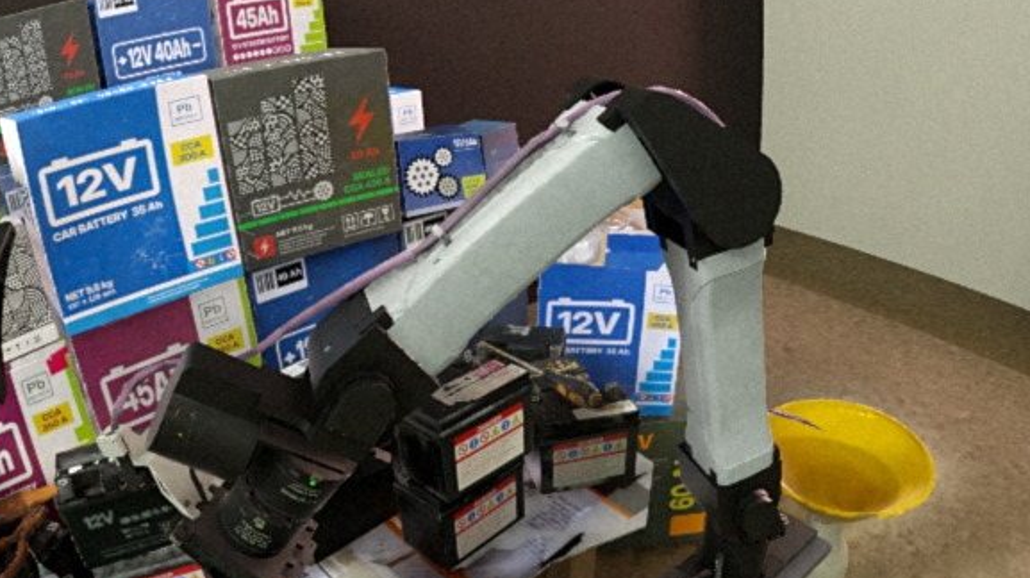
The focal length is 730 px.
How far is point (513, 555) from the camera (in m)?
0.704
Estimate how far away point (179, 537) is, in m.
0.476
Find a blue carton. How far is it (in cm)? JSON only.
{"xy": [145, 195], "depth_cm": 68.3}
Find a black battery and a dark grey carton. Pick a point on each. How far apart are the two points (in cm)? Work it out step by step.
Black battery: pixel (456, 459), depth: about 63.5 cm
Dark grey carton: pixel (293, 107), depth: about 73.2 cm
Gap across the image: about 39.4 cm
Depth gap = 73.2 - 63.5 = 9.7 cm
Total distance = sqrt(gap across the image^2 + depth gap^2) = sqrt(39.4^2 + 9.7^2) = 40.6 cm
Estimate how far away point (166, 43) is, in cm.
110.1
